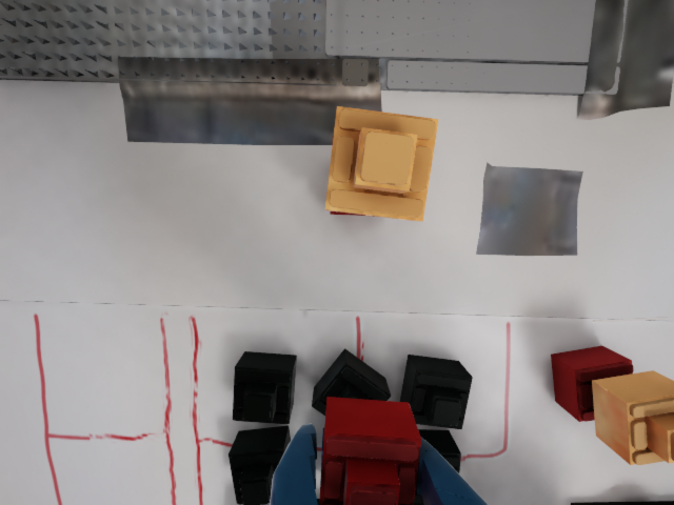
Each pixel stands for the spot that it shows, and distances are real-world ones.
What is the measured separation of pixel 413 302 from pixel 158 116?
0.180 m

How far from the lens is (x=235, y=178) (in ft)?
0.577

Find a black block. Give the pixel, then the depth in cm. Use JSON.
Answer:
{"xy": [258, 402], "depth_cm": 15.9}

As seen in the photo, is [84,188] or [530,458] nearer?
[84,188]

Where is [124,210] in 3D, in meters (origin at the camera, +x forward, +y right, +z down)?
(0.177, -0.122, -0.024)

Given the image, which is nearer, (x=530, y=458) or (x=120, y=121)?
(x=120, y=121)

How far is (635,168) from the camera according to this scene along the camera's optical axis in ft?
0.581

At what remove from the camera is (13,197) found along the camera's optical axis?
0.176m

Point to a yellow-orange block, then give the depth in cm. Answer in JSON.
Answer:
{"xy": [398, 178], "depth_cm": 8.6}

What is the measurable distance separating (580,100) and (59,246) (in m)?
0.309

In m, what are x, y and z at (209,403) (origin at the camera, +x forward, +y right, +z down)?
(0.192, -0.080, 0.094)

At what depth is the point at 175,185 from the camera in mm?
176

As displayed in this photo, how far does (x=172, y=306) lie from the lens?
0.606 feet

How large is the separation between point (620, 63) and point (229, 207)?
0.757 feet

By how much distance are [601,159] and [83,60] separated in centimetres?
29.2

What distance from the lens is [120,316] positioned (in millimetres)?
185

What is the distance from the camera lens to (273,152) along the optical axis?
0.571 feet

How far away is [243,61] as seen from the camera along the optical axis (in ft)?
0.540

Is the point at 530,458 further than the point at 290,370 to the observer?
Yes
